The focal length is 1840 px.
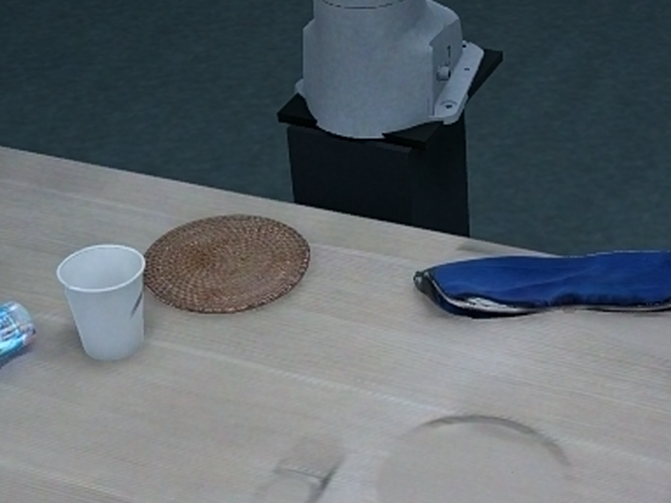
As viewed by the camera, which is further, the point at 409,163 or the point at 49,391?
the point at 409,163

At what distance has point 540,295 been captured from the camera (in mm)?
1612

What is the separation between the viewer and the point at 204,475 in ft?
4.813

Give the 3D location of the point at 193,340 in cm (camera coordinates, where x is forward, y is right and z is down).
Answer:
(161.7, -12.4, 7.8)

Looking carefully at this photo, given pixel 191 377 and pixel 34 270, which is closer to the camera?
pixel 191 377

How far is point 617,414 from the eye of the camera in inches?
58.63

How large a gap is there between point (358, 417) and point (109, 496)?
212 millimetres

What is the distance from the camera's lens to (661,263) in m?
1.631

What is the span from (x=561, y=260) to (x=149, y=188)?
0.432m

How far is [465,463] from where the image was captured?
1454 millimetres

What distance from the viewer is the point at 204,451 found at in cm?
149.2

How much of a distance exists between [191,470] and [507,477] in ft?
0.825

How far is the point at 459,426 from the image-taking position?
1492 mm

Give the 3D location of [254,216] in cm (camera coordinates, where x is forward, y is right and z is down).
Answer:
(176.6, -7.7, -3.4)

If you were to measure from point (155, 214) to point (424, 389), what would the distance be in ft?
1.274

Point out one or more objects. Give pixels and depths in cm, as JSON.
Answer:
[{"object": "white cup", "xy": [98, 276], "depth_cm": 162.0}, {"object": "brown woven coaster", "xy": [179, 269], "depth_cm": 170.2}]

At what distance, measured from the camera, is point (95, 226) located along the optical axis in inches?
70.12

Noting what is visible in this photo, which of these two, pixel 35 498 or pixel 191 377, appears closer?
pixel 35 498
